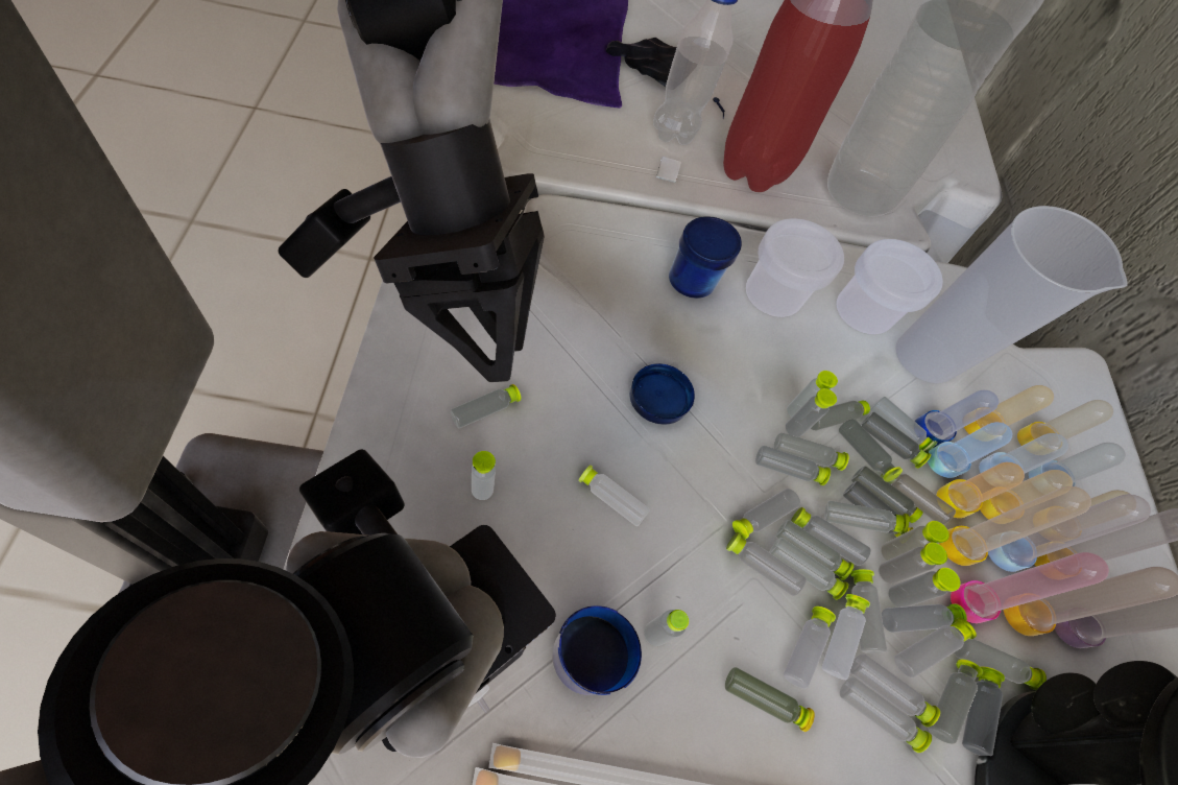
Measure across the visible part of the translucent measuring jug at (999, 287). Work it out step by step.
Actual size ≈ 8.4 cm
Edges: (981, 253), (1025, 337)
Apparent size = √((1025 − 981)² + (337 − 253)²) = 95 px
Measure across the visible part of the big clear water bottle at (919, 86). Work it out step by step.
Actual size ≈ 9.2 cm
Edges: (886, 64), (962, 116)
Apparent size = √((962 − 886)² + (116 − 64)²) = 92 px
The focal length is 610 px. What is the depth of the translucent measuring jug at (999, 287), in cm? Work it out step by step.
Distance from the camera = focal length × actual size ÷ apparent size = 610 × 8.4 ÷ 95 = 53.9 cm
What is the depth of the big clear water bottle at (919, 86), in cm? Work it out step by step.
Distance from the camera = focal length × actual size ÷ apparent size = 610 × 9.2 ÷ 92 = 61.0 cm
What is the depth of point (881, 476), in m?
0.57
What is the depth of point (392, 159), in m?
0.30
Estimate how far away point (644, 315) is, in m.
0.64
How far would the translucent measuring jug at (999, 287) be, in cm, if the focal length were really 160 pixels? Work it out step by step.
Distance from the camera = focal length × actual size ÷ apparent size = 160 × 8.4 ÷ 95 = 14.1 cm
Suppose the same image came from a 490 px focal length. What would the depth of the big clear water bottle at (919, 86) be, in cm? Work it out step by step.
Distance from the camera = focal length × actual size ÷ apparent size = 490 × 9.2 ÷ 92 = 49.0 cm
